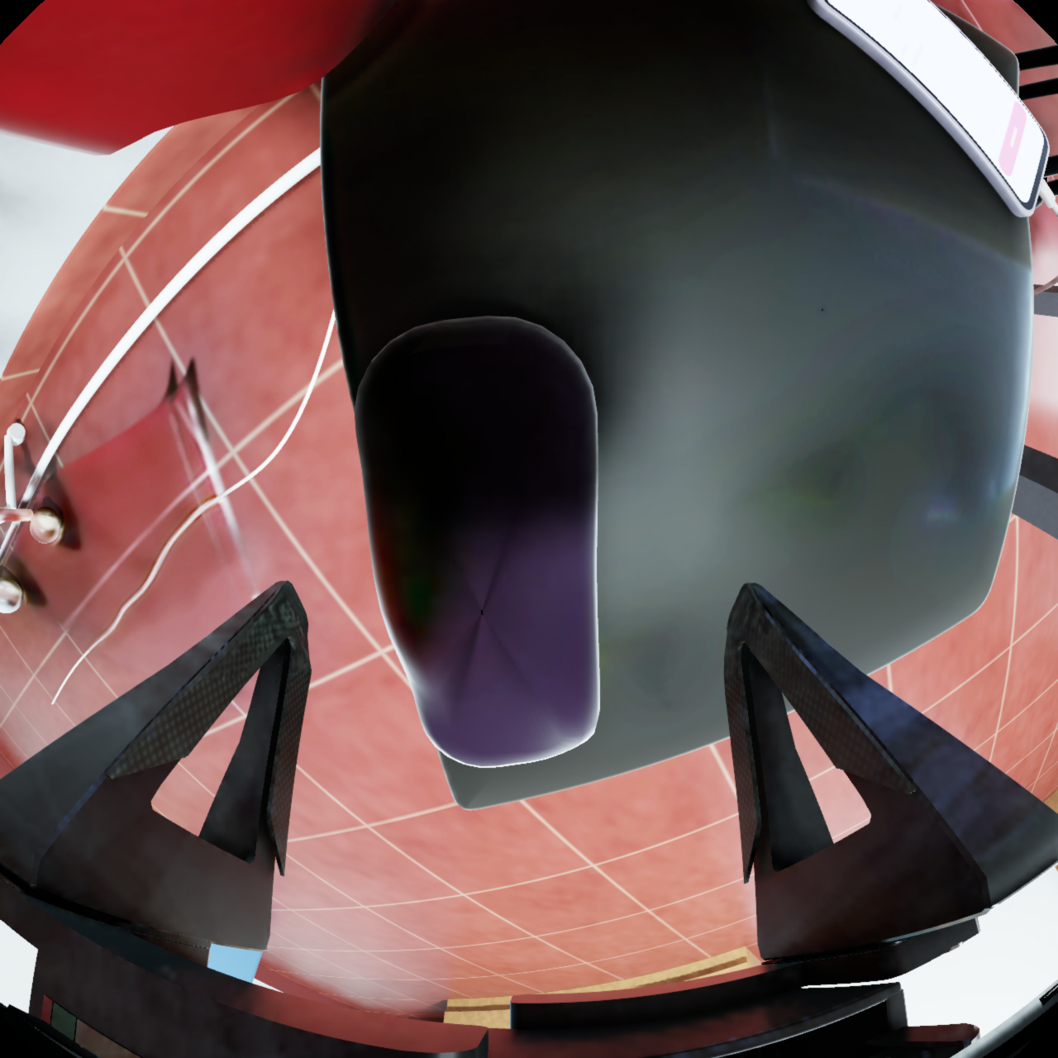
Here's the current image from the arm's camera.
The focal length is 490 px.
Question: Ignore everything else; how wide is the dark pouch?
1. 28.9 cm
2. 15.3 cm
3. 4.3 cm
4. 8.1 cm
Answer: 4

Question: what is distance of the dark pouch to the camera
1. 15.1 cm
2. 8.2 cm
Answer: 1

